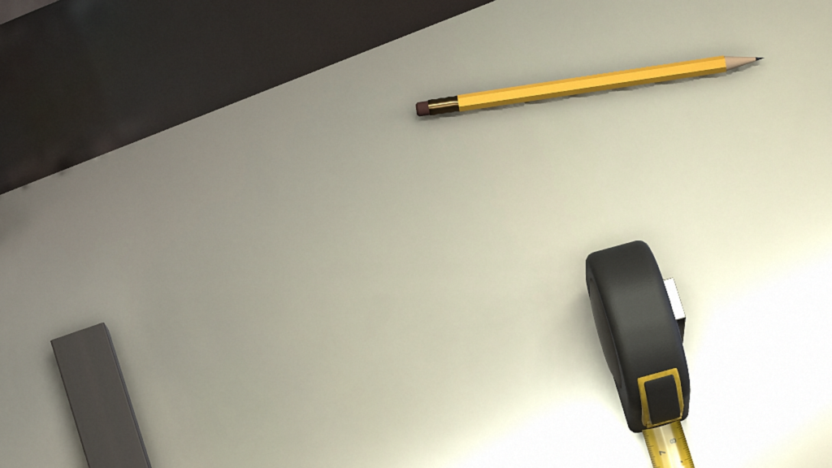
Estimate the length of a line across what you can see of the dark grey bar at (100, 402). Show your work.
Physical span ≈ 2.6 cm
Opposite edges: (72, 412), (129, 394)
Span in pixels = √((129 - 72)² + (412 - 394)²) = 60 px
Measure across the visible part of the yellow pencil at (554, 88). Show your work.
Physical span ≈ 16.4 cm
Opposite edges: (416, 109), (763, 57)
Span in pixels = √((763 - 416)² + (109 - 57)²) = 351 px
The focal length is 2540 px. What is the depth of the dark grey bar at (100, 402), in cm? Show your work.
Depth = focal length × physical span / span in pixels = 2540 × 2.6 / 60 = 110.1 cm
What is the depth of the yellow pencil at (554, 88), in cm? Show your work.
Depth = focal length × physical span / span in pixels = 2540 × 16.4 / 351 = 118.7 cm
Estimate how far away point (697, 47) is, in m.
1.19
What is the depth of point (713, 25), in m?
1.20
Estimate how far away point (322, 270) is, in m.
1.17
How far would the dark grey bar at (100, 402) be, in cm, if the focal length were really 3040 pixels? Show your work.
Depth = focal length × physical span / span in pixels = 3040 × 2.6 / 60 = 131.7 cm
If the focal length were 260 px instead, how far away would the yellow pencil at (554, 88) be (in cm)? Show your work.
Depth = focal length × physical span / span in pixels = 260 × 16.4 / 351 = 12.1 cm
